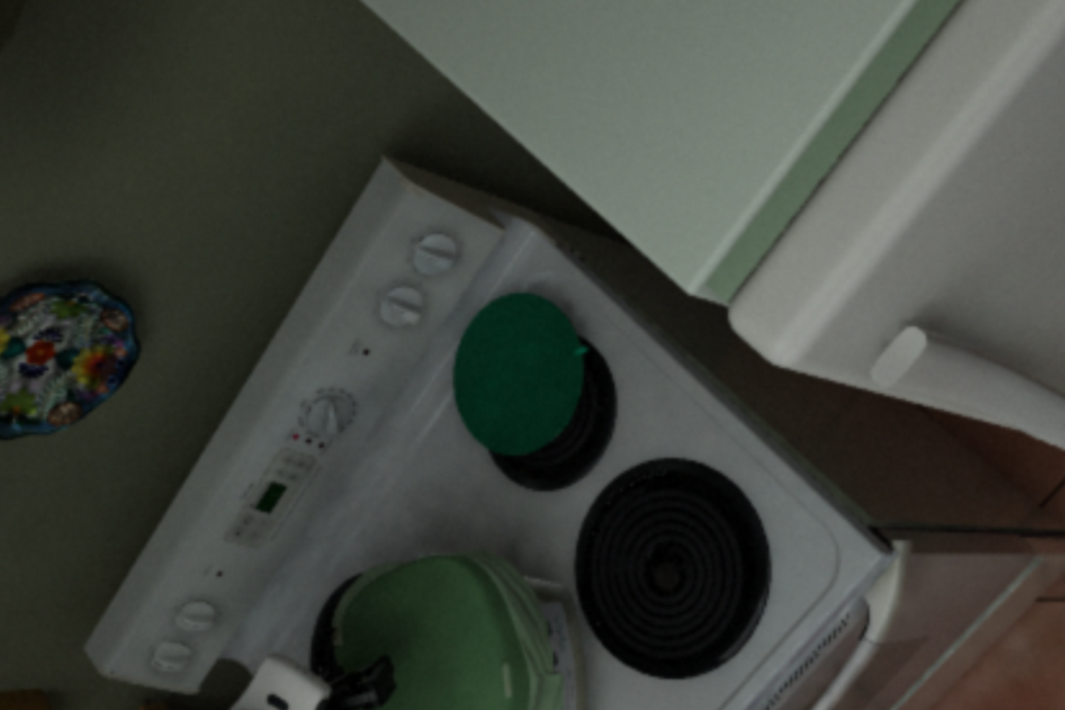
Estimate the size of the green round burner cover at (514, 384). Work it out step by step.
Real span ≈ 19.1 cm
Edge pixels: (493, 450), (543, 298)
Span in the image = √((543 - 493)² + (450 - 298)²) = 160 px
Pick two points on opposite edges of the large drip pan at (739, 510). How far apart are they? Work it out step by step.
Real span ≈ 24.6 cm
Edge pixels: (672, 458), (672, 679)
Span in the image = 679 - 458 = 221 px
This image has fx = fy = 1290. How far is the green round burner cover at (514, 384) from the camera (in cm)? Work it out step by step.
Depth = focal length · real span / span in the image = 1290 · 19.1 / 160 = 154.0 cm
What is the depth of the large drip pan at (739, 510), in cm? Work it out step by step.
Depth = focal length · real span / span in the image = 1290 · 24.6 / 221 = 143.6 cm
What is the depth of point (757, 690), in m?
1.379
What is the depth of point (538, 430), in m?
1.531
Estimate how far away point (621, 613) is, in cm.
149.9
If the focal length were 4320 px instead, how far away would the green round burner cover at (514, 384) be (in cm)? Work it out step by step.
Depth = focal length · real span / span in the image = 4320 · 19.1 / 160 = 515.7 cm
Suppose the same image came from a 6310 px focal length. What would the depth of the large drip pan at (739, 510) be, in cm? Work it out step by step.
Depth = focal length · real span / span in the image = 6310 · 24.6 / 221 = 702.4 cm
